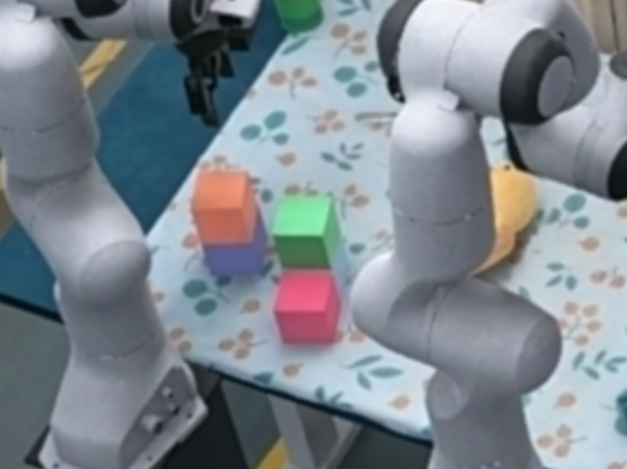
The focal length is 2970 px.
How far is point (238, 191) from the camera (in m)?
4.026
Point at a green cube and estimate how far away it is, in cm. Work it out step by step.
Position in the image: (308, 217)
Edges: (305, 269), (308, 196)
Apparent size = sqrt((308 - 305)**2 + (269 - 196)**2) = 73 px
True size ~ 9.8 cm
Distance = focal length * true size / apparent size = 2970 * 9.8 / 73 = 398.7 cm
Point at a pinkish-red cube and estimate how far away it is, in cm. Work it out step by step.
Position in the image: (321, 307)
Edges: (307, 272), (307, 343)
Apparent size = 343 - 272 = 71 px
True size ~ 9.6 cm
Distance = focal length * true size / apparent size = 2970 * 9.6 / 71 = 401.6 cm
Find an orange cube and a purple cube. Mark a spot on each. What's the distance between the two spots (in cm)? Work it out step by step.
Orange cube: pixel (212, 217), depth ~ 402.4 cm
Purple cube: pixel (243, 251), depth ~ 407.9 cm
Offset in the image plane ~ 5.4 cm
Depth offset = 407.9 - 402.4 = 5.5 cm
Distance = sqrt(offset in the image plane**2 + depth offset**2) = sqrt(5.4**2 + 5.5**2) = 7.7 cm
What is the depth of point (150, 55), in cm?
441.5
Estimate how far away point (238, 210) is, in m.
4.012
